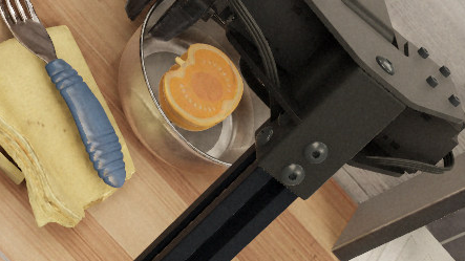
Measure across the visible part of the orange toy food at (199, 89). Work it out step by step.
True size ≈ 4.7 cm
Opposite edges: (174, 64), (227, 117)
Size in pixels = √((227 − 174)² + (117 − 64)²) = 75 px
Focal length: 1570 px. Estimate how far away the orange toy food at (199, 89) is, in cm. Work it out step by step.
Depth = focal length × true size / size in pixels = 1570 × 4.7 / 75 = 98.4 cm
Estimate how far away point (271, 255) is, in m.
0.996
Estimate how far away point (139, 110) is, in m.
0.933
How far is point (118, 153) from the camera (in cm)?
91.2
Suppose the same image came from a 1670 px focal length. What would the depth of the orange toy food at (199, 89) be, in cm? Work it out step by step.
Depth = focal length × true size / size in pixels = 1670 × 4.7 / 75 = 104.7 cm
